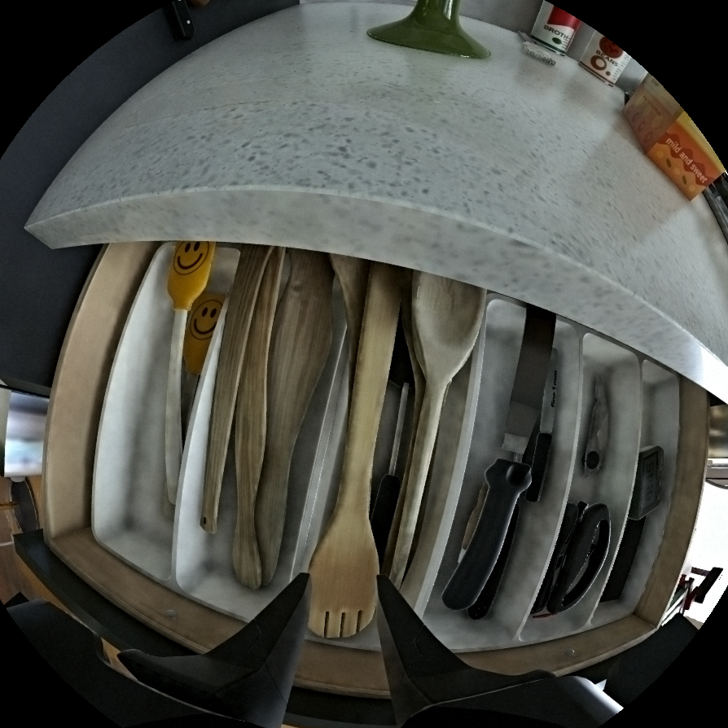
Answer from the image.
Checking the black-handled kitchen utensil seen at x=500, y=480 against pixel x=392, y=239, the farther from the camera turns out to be the black-handled kitchen utensil seen at x=500, y=480.
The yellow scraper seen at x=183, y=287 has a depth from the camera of 19.5 centimeters.
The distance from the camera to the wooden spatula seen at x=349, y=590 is 15.3 centimeters.
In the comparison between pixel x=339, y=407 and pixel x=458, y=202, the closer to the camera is pixel x=458, y=202.
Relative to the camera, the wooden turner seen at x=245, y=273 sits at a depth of 19.0 centimeters.
